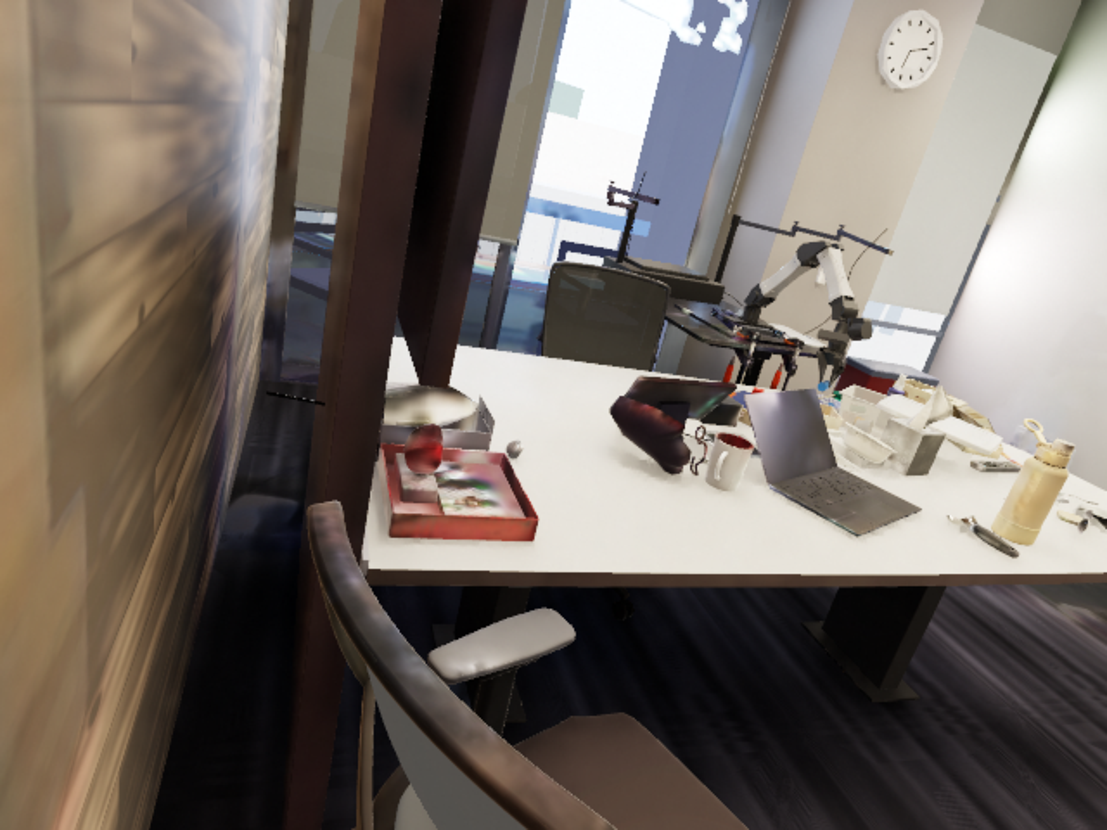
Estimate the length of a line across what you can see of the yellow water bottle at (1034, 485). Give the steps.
True span ≈ 24.5 cm
Endpoints: (1016, 542), (1048, 442)
Span in pixels = √((1048 − 1016)² + (542 − 442)²) = 105 px
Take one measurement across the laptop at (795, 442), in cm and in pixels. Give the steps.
True span ≈ 40.5 cm
Endpoints: (753, 394), (873, 530)
Span in pixels = √((873 − 753)² + (530 − 394)²) = 181 px
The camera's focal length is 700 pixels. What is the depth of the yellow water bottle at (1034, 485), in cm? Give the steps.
Depth = focal length × true span ÷ span in pixels = 700 × 24.5 ÷ 105 = 163.3 cm
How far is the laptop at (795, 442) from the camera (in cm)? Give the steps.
Depth = focal length × true span ÷ span in pixels = 700 × 40.5 ÷ 181 = 156.6 cm
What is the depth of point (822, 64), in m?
3.276
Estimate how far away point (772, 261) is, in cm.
352.5
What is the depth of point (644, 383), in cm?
163.2
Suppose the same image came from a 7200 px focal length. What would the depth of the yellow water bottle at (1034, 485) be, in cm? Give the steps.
Depth = focal length × true span ÷ span in pixels = 7200 × 24.5 ÷ 105 = 1680.0 cm
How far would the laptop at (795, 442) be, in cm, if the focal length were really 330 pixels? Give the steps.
Depth = focal length × true span ÷ span in pixels = 330 × 40.5 ÷ 181 = 73.8 cm
